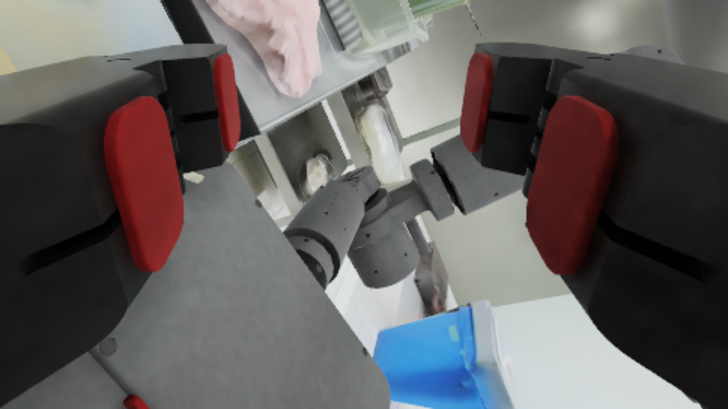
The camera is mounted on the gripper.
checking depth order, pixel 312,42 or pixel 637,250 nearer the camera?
pixel 637,250
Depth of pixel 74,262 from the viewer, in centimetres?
6 cm
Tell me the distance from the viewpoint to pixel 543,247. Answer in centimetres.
9 cm
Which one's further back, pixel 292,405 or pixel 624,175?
pixel 292,405
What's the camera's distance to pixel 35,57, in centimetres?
11 cm
